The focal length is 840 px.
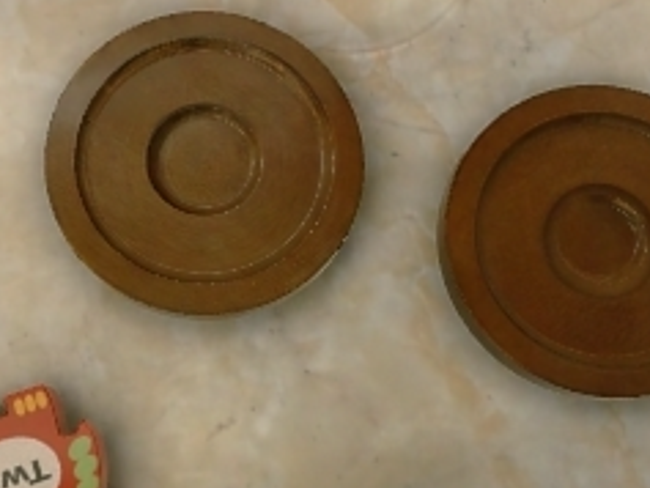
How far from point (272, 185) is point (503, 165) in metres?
0.081

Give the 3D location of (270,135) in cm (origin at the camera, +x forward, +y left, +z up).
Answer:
(29.8, 2.0, 3.8)

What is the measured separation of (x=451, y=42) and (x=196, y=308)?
13.9 cm

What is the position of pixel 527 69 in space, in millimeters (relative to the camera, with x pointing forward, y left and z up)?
(326, -74, 64)

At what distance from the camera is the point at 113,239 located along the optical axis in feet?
0.923

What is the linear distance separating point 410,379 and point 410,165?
0.077m

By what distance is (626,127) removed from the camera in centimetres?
31.5

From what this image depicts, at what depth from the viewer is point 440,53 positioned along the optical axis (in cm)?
32.3

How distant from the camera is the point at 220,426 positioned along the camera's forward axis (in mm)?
281

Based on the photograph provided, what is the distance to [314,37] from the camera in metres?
0.319

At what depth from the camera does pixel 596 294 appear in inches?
11.80

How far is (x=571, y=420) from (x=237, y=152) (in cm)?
14.8

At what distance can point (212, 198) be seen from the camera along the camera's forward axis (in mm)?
293

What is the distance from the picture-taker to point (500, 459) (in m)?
0.290
